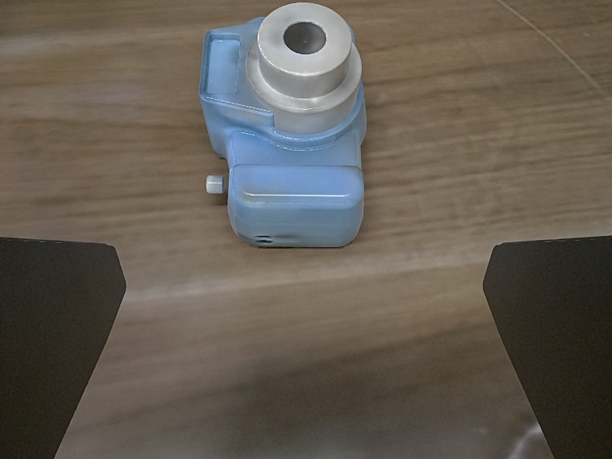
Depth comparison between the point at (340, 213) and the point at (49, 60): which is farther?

point at (49, 60)

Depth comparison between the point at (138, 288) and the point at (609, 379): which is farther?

point at (138, 288)

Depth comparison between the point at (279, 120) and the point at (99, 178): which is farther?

point at (99, 178)

